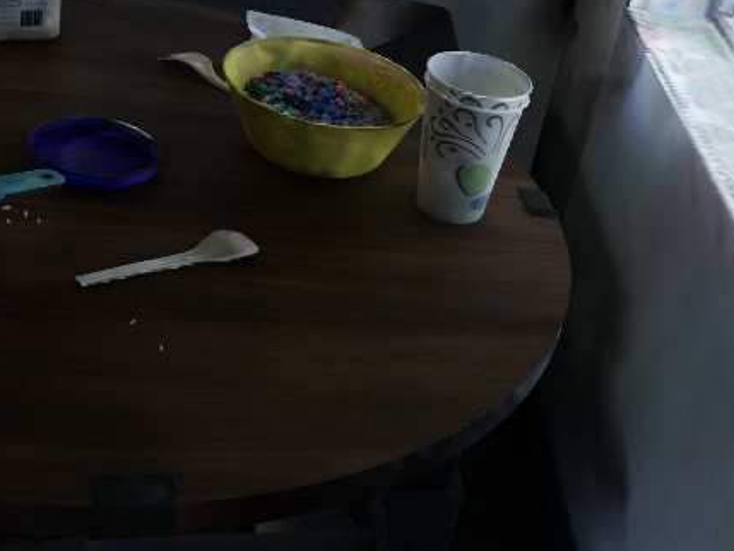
Give me the range from the camera to the yellow bowl @ (310, 139). Measure in feet. The depth is 3.6 feet.
How much distance separates the camera from the spot at pixel (35, 197), in feet? Roughly 3.4 feet from the viewpoint.
So how far away from us is the white plastic spoon @ (214, 248) in this picture, in feet? It's 3.3 feet away.
Based on this photo, what's the distance between the yellow bowl @ (310, 139) and the spot at pixel (291, 11), in feet? Roughly 4.1 feet in a straight line.
Please verify whether the lens is less than 2 feet from the spot at pixel (267, 550). no
does the paper cup @ (485, 82) exceed 8 feet in distance from the camera no
Need to know the nearer one: the spot at pixel (589, 245) or the spot at pixel (194, 47). The spot at pixel (194, 47) sits closer.
What depth would a depth sensor at the camera report for the spot at pixel (517, 295), in feet? Around 3.4 feet.
